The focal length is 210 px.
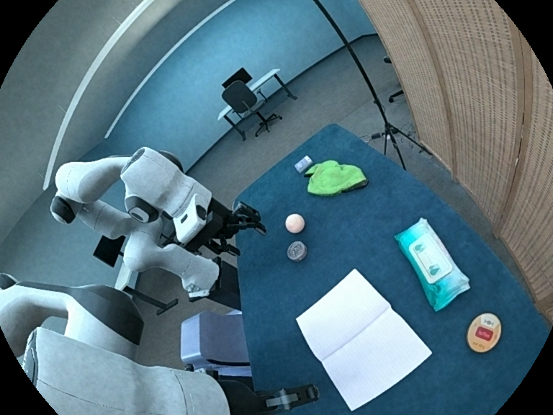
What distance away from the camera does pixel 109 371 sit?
7.7cm

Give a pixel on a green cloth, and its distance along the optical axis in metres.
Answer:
[333, 179], 0.710 metres

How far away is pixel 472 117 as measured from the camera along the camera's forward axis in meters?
0.545

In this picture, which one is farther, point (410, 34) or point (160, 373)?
point (410, 34)

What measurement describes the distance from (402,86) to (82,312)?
169.4 cm

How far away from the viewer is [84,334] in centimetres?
11.6

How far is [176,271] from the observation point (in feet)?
2.353

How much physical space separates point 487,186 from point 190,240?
4.128ft

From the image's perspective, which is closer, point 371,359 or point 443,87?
point 371,359

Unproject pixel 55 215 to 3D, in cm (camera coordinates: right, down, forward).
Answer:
(-68.3, 2.3, 37.5)

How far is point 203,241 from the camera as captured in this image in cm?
36.7

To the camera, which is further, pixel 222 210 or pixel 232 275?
pixel 232 275

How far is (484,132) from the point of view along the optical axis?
1.667ft

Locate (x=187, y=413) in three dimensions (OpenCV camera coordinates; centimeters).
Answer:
(-6.9, 15.9, 9.3)

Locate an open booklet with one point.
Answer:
[370,330]

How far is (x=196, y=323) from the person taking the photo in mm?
698

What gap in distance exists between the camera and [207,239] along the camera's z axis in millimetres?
366

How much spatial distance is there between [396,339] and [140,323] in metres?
0.459

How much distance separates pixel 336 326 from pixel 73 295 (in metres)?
0.501
